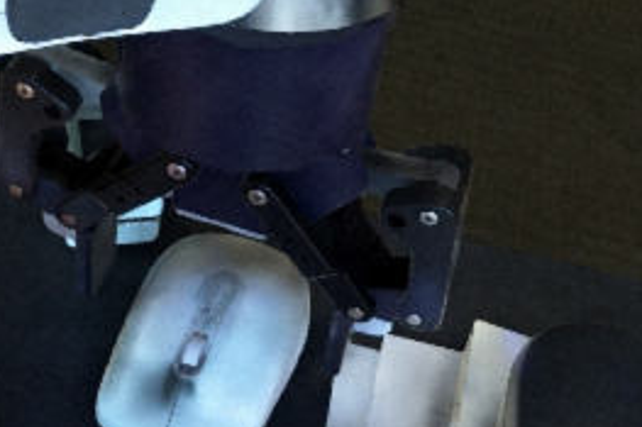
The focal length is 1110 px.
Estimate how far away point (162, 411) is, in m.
0.372
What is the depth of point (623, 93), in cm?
176.1
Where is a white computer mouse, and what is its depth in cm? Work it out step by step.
Position in the image: (225, 350)
Opposite edges: (129, 314), (285, 385)
Size in the image = √((285 - 129)² + (385 - 314)²) = 171 px
Physical size ≈ 6.0 cm
Depth = focal length · physical size / size in the image = 1110 · 6.0 / 171 = 38.9 cm
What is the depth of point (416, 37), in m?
1.765
